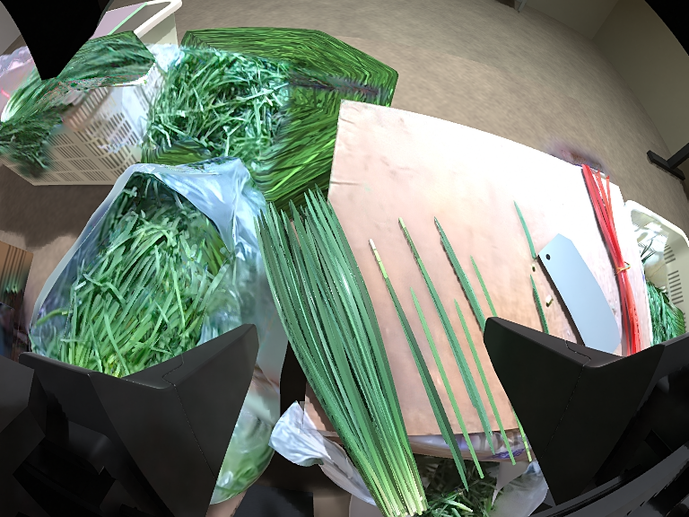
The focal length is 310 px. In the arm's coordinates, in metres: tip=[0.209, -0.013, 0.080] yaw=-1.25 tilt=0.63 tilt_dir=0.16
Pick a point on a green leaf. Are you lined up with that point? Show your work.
Green leaf: at (441, 371)
Where the gripper would land if it went straight down: (337, 355)
Offset right in the picture ≈ 0.112 m
Offset up in the picture ≈ -0.020 m
Picture right, in the arm's axes = (cos(yaw), sin(yaw)) = (cos(-1.25), sin(-1.25)) = (0.315, -0.949)
Picture up, in the arm's axes = (-sin(yaw), cos(yaw)) = (0.949, 0.315)
Move = offset right * picture right + offset up * picture up = 0.112 * (0.315, -0.949) + (-0.020) * (0.949, 0.315) = (0.016, -0.113) m
Target = tip + move = (0.209, -0.013) + (0.016, -0.113) = (0.225, -0.126) m
Distance to move = sqrt(0.016^2 + (-0.113)^2) = 0.114 m
Lined up (within 0.02 m)? 0.114 >= 0.02, so no
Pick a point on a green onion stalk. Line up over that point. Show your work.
Green onion stalk: at (448, 328)
Where the gripper would land if it went straight down: (337, 355)
Offset right in the picture ≈ 0.122 m
Offset up in the picture ≈ 0.024 m
Picture right, in the arm's axes = (cos(yaw), sin(yaw)) = (cos(-1.25), sin(-1.25)) = (0.315, -0.949)
Picture up, in the arm's axes = (-sin(yaw), cos(yaw)) = (0.949, 0.315)
Move = offset right * picture right + offset up * picture up = 0.122 * (0.315, -0.949) + 0.024 * (0.949, 0.315) = (0.061, -0.108) m
Target = tip + move = (0.209, -0.013) + (0.061, -0.108) = (0.270, -0.121) m
Distance to move = sqrt(0.061^2 + (-0.108)^2) = 0.124 m
Lined up before the move (within 0.02 m)? 0.124 >= 0.02, so no
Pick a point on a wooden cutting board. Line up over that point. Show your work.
Wooden cutting board: at (549, 197)
Where the gripper would land if it went straight down: (337, 355)
Offset right in the picture ≈ 0.338 m
Offset up in the picture ≈ 0.212 m
Picture right, in the arm's axes = (cos(yaw), sin(yaw)) = (cos(-1.25), sin(-1.25)) = (0.315, -0.949)
Picture up, in the arm's axes = (-sin(yaw), cos(yaw)) = (0.949, 0.315)
Move = offset right * picture right + offset up * picture up = 0.338 * (0.315, -0.949) + 0.212 * (0.949, 0.315) = (0.308, -0.254) m
Target = tip + move = (0.209, -0.013) + (0.308, -0.254) = (0.517, -0.267) m
Distance to move = sqrt(0.308^2 + (-0.254)^2) = 0.399 m
Lined up before the move (within 0.02 m)? 0.399 >= 0.02, so no
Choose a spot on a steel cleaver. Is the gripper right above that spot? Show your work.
Steel cleaver: at (568, 280)
Where the gripper would land if it went straight down: (337, 355)
Offset right in the picture ≈ 0.322 m
Offset up in the picture ≈ 0.075 m
Picture right, in the arm's axes = (cos(yaw), sin(yaw)) = (cos(-1.25), sin(-1.25)) = (0.315, -0.949)
Picture up, in the arm's axes = (-sin(yaw), cos(yaw)) = (0.949, 0.315)
Move = offset right * picture right + offset up * picture up = 0.322 * (0.315, -0.949) + 0.075 * (0.949, 0.315) = (0.173, -0.282) m
Target = tip + move = (0.209, -0.013) + (0.173, -0.282) = (0.382, -0.295) m
Distance to move = sqrt(0.173^2 + (-0.282)^2) = 0.331 m
Lined up (within 0.02 m)? 0.331 >= 0.02, so no
